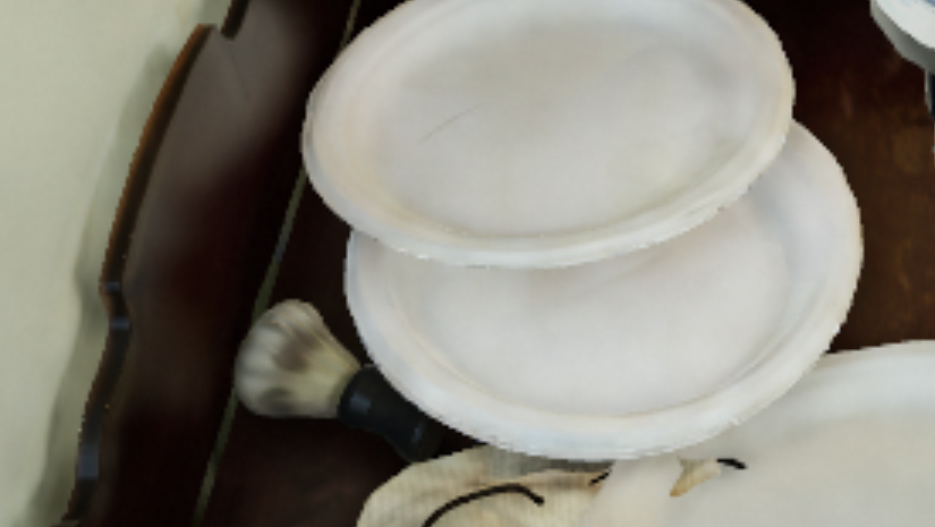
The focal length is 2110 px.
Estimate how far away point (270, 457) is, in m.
1.036
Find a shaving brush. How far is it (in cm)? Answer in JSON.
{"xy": [314, 382], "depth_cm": 102.4}
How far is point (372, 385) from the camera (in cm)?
101.9
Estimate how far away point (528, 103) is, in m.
1.135
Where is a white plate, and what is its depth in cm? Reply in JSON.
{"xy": [617, 79], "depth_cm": 114.7}
